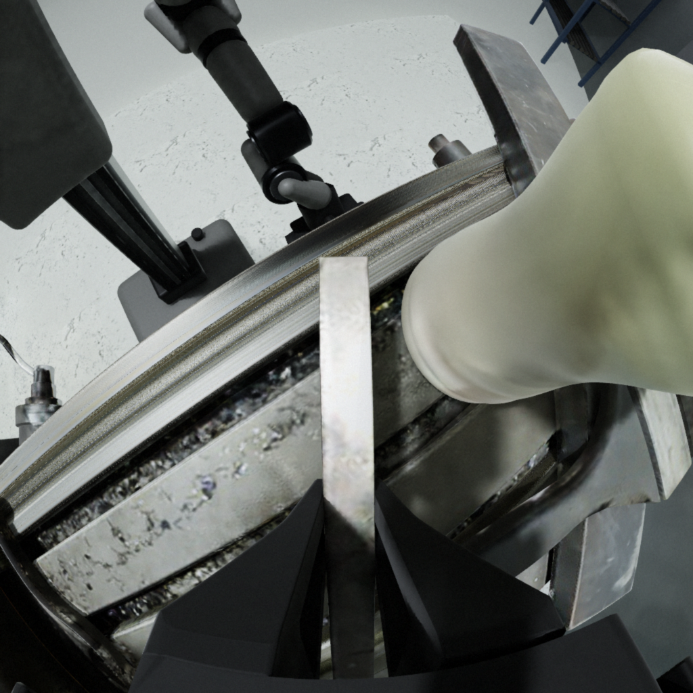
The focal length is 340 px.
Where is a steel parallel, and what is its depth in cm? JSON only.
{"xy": [354, 310], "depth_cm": 9.7}
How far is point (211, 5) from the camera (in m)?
0.261
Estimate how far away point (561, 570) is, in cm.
14.4
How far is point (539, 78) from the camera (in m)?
0.182
